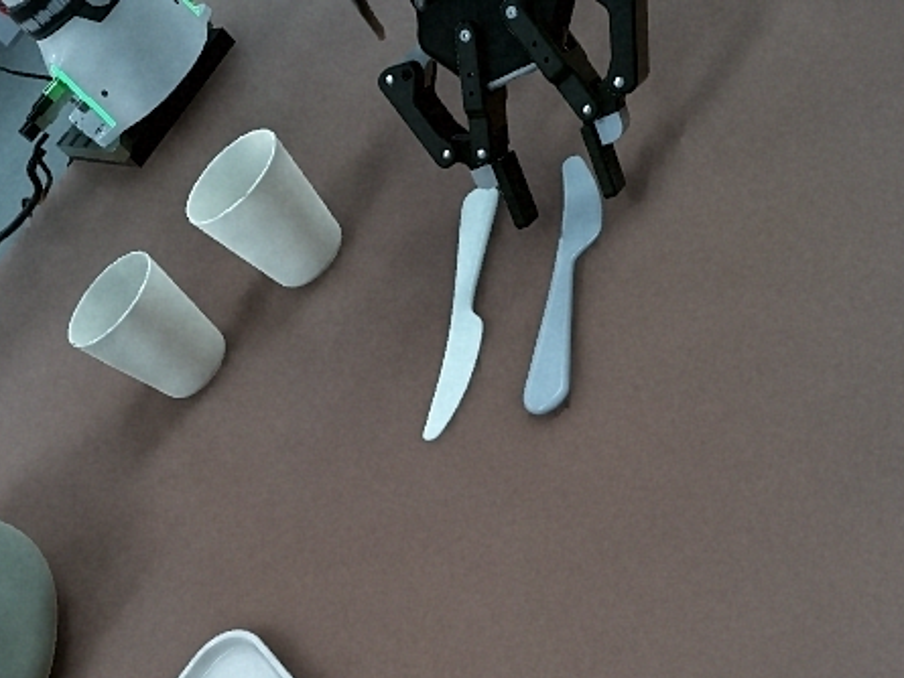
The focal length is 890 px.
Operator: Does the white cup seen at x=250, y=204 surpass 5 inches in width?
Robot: No
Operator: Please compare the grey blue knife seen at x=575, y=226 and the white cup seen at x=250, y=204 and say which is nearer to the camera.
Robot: The grey blue knife
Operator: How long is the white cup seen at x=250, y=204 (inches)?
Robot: 4.2 inches
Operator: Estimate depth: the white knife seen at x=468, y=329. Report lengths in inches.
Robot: 18.7 inches
